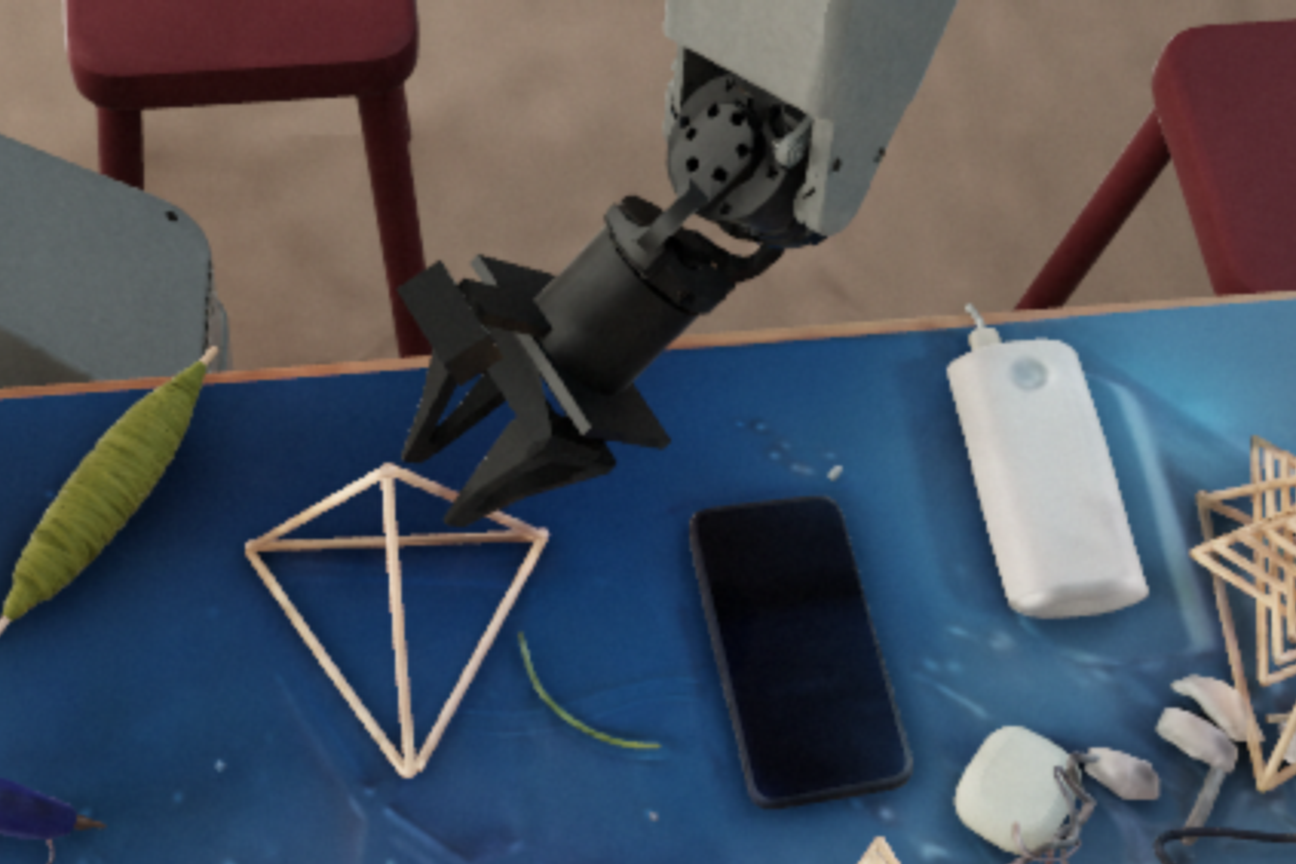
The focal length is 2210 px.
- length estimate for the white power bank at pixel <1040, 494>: 154 millimetres
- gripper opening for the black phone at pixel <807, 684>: 83 millimetres
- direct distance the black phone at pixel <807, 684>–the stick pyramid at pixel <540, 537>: 155 millimetres
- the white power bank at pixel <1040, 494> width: 71 millimetres
